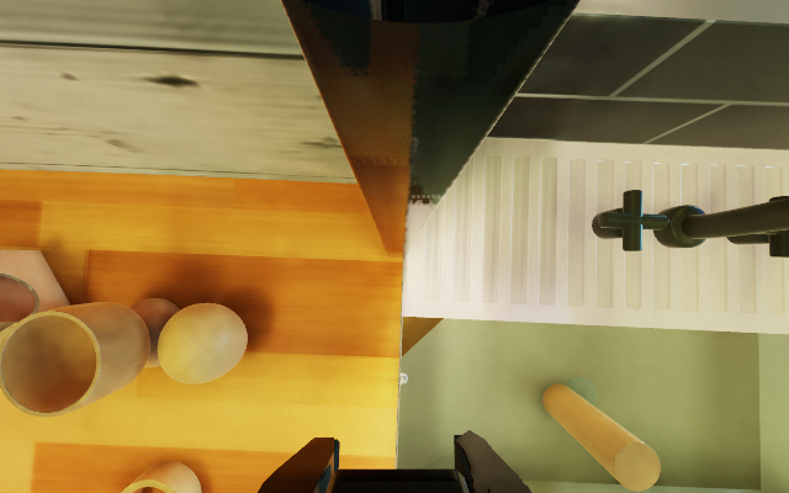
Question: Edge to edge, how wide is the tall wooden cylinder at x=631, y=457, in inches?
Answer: 1.1 in

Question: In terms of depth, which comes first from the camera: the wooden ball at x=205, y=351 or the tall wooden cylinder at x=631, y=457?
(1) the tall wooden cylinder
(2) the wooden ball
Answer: (2)

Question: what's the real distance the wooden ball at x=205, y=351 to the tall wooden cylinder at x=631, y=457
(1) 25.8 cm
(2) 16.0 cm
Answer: (1)

